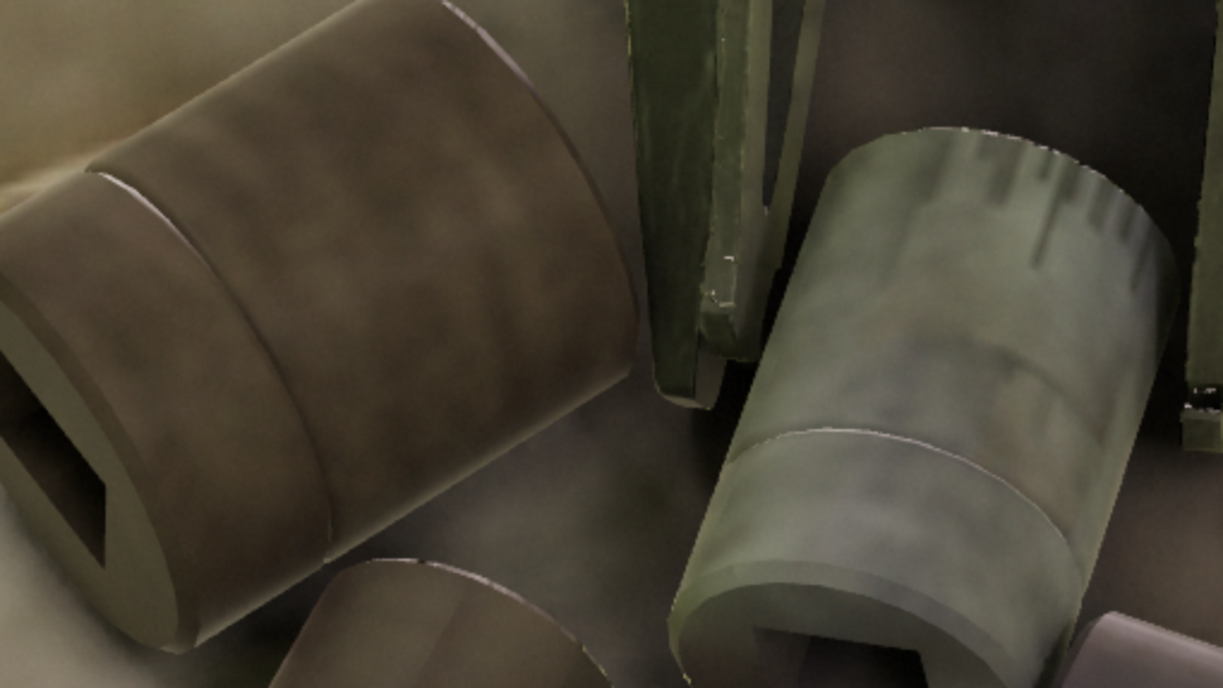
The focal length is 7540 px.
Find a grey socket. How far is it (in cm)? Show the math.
Location: (898, 408)
Edges: (748, 394), (1107, 523)
Size in pixels = sqrt((1107 - 748)^2 + (523 - 394)^2) = 381 px
Real size: about 2.5 cm
Distance from the camera = focal length * real size / size in pixels = 7540 * 2.5 / 381 = 49.5 cm
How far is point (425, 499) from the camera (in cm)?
51.0
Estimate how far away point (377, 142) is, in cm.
50.1
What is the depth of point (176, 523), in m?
0.494
